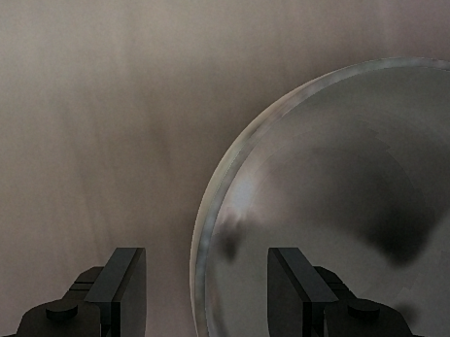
Input: Is the gripper lined up with the point at [311, 141] to within 20mm? Answer yes or no.
Output: No.
Input: Teleop check: in the wrist view, should I jog up or down to line up with the point at [416, 118], and how far? Use a full sentence.
Output: In the gripper frame, the vertical correction needed to align with the point at [416, 118] is 41mm up.
Input: How far left or right of the fingertips is the point at [416, 118]? Use a full sentence.
Output: The horizontal offset in the image from the tool tip to the point at [416, 118] is 71mm right.
